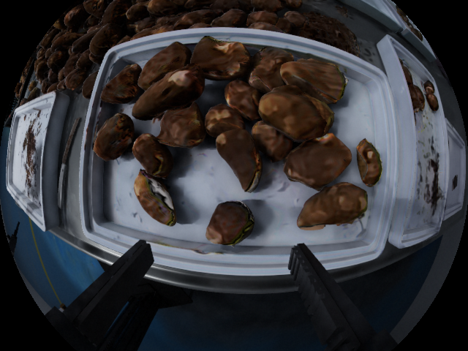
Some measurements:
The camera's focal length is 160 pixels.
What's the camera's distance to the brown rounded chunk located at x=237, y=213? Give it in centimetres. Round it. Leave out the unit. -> 15
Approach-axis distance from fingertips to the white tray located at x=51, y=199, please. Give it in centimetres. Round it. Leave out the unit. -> 11
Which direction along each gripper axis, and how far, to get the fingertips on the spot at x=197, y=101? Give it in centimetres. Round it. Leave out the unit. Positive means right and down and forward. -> -4, -11, 13
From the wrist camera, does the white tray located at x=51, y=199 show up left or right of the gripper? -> left
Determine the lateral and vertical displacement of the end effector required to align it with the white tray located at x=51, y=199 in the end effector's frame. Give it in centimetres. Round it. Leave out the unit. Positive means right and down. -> -38, 3
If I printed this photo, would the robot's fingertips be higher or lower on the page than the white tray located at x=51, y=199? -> lower
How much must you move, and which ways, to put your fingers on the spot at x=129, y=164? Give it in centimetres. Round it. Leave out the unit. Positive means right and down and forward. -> -13, -4, 12
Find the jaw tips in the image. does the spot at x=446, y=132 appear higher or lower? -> higher
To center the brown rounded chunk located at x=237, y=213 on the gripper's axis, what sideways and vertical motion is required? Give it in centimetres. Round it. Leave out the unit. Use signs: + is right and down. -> 1, 1
